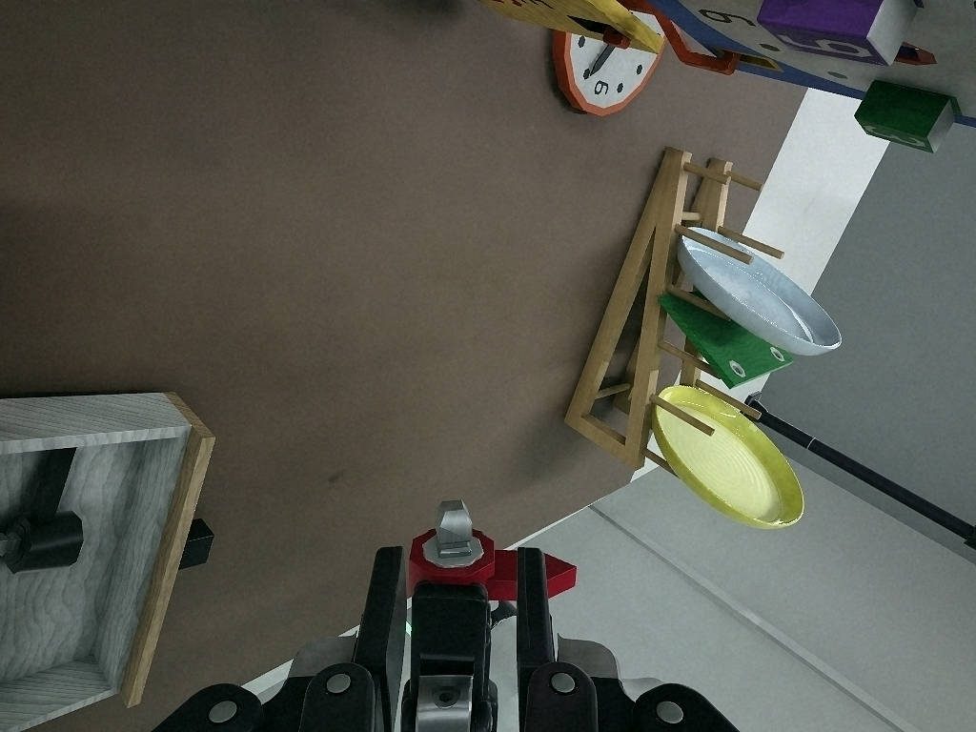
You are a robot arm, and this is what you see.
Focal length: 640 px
Question: The gripper needs to line up with the surface at [23, 511]; what side-to-side move does that take? A rough figure will do.
Answer: Left by 9 inches

Question: Align with the surface at [146, 212]: left or right?
Answer: Left

Question: Is the surface at [450, 649] less than 1 inch from where the fingers end?
Answer: Nope

Question: With 3 inches more along my pointing direction, would I still be short of the surface at [23, 511]?
Answer: Yep

Question: How far is the surface at [146, 212] from the tool's pointing line, up or down, in the wrist camera image? A rough figure will do.
Answer: Up by 3 inches

Question: Along the approach axis only, how far from the fingertips to the surface at [146, 212]? A rough figure will do.
Answer: 7 inches

